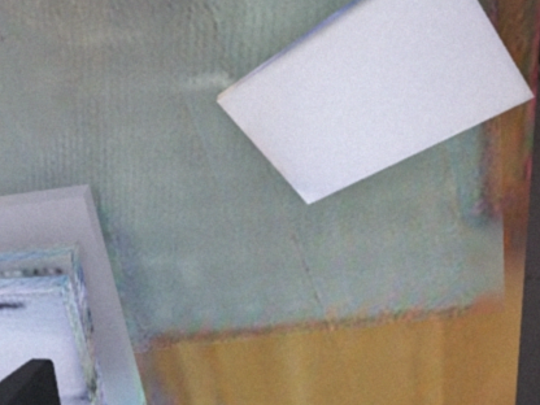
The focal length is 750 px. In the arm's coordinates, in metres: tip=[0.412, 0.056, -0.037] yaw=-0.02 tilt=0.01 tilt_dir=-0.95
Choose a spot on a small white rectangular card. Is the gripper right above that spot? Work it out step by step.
Small white rectangular card: pixel (340, 127)
Spot straight below the gripper: (294, 200)
Error right in the image ≈ 0.009 m
Error up in the image ≈ 0.018 m
Image right, in the arm's axes = (cos(yaw), sin(yaw)) = (cos(-0.02), sin(-0.02)) = (1.000, -0.020)
Image up, in the arm's axes = (-sin(yaw), cos(yaw)) = (0.020, 1.000)
Move = error right · image right + error up · image up = 0.009 · (1.000, -0.020) + 0.018 · (0.020, 1.000) = (0.009, 0.018) m
Goal = tip + move = (0.412, 0.056) + (0.009, 0.018) = (0.421, 0.074) m
Distance to move = √(0.009² + 0.018²) = 0.02012 m
Lined up (within 0.02 m)? 0.02012 ≥ 0.02, so no
